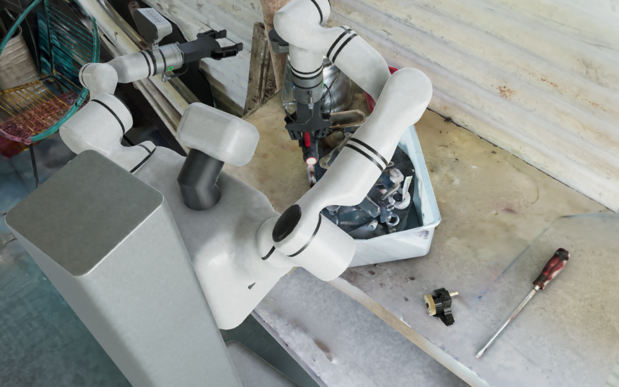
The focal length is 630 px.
1. Find the distance between the colorful woven cord chair @ (73, 109) and the camera. I need it in m.
about 2.44 meters
2. Estimate the camera's range to the long screwdriver @ (551, 269). I need it in m.
about 1.30 meters
3. Is pixel (197, 193) nearer to the camera than the metal scrap @ (391, 178), or the other way round?
pixel (197, 193)
4. closest to cam between the black gearbox @ (440, 304) and pixel (89, 308)?
pixel (89, 308)
5. Checking: how far is pixel (127, 218) from my camera right now? I need it in m.
about 0.84 meters
